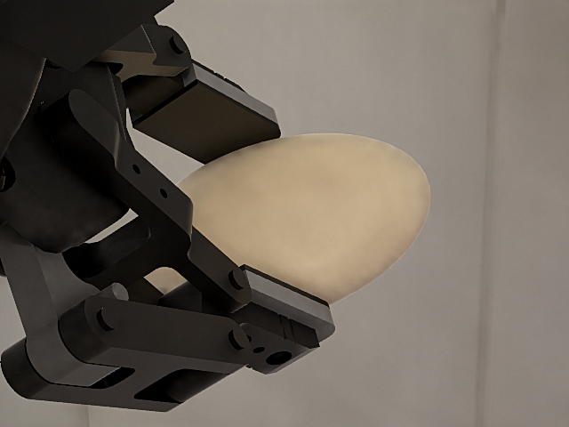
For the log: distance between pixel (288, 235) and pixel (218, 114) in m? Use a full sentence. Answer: As the crow flies, pixel (288, 235) to pixel (218, 114) is 0.039 m.
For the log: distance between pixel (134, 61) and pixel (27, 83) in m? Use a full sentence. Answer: As the crow flies, pixel (134, 61) to pixel (27, 83) is 0.079 m.
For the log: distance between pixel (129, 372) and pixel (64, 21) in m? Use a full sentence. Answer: As the crow flies, pixel (129, 372) to pixel (64, 21) is 0.101 m.
